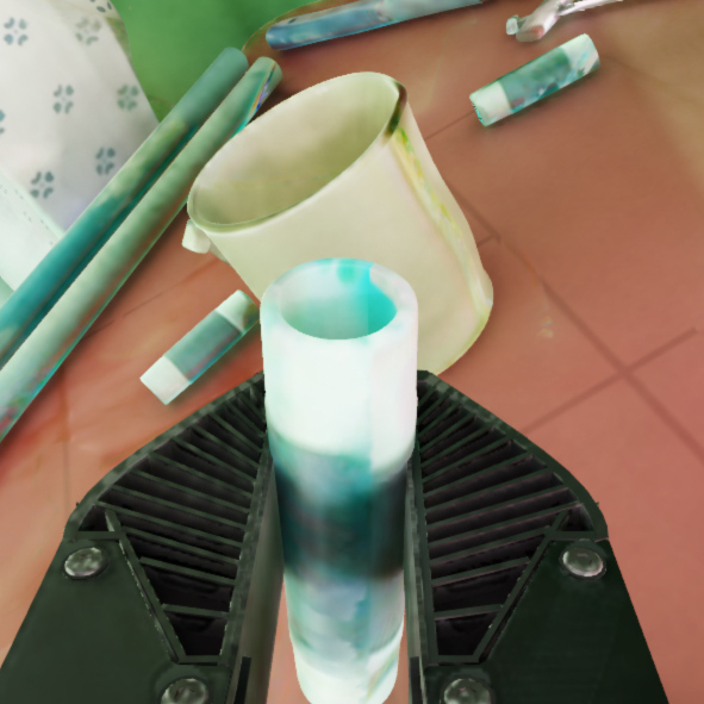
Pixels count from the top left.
**Which is closest to the camera between the long green pipe at (265,74) and the short pipe at (234,328)?
[A] the short pipe [B] the long green pipe**
A

**Which is closest to the camera between the spot at (49,542) and the pipe nipple at (352,404)?
[A] the pipe nipple at (352,404) [B] the spot at (49,542)**
A

**Which is closest to the camera between the spot at (599,94) and the spot at (392,448)?
[A] the spot at (599,94) [B] the spot at (392,448)**
B

**Which is closest to the camera between the spot at (249,404) and the spot at (548,367)?
[A] the spot at (548,367) [B] the spot at (249,404)**
B

**Which is closest to the camera between the spot at (488,449) and the spot at (43,286)?
[A] the spot at (43,286) [B] the spot at (488,449)**
B

**The pipe nipple at (352,404) to the spot at (249,404), how far?
[A] 4.8 cm [B] 3.1 cm [C] 2.0 cm**
B

